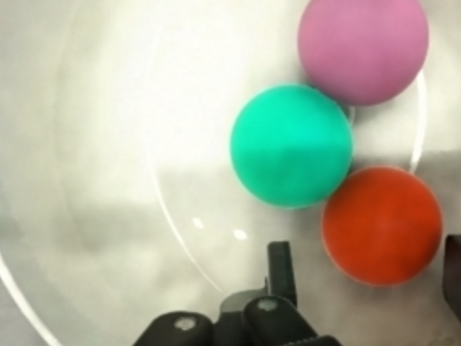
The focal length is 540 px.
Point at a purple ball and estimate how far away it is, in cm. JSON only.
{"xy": [352, 52], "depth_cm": 14.8}
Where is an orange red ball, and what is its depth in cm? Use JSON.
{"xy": [363, 240], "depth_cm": 16.3}
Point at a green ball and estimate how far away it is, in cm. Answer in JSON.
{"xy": [304, 137], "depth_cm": 15.7}
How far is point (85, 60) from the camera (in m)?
0.160
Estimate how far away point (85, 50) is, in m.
0.159
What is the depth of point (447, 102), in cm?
18.8
